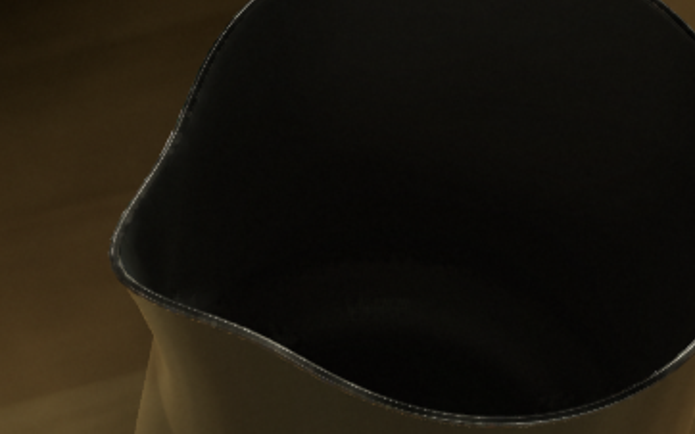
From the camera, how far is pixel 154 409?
16.20 inches

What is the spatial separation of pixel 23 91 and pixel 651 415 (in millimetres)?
138

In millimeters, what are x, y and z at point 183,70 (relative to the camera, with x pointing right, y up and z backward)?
(-24, 21, -481)

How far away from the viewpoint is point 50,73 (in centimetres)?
47.8

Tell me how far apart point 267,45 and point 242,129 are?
0.017m

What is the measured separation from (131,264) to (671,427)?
2.57 inches

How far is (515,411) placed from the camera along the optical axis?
45.6cm

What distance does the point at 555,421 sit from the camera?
0.359 meters

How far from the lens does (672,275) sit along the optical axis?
418 millimetres

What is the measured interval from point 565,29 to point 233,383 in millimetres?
66

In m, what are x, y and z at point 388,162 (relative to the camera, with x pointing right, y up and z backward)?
(0.005, 0.007, -0.436)

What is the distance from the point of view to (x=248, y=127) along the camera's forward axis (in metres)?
0.410

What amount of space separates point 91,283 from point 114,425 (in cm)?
2.2

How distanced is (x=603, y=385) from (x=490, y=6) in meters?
0.071

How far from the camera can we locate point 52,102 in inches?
18.71

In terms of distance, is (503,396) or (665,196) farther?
(503,396)

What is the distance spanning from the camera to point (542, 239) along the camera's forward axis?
0.444 metres

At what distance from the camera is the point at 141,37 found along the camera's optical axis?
483 millimetres

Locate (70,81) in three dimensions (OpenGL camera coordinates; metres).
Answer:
(-0.040, 0.019, -0.477)
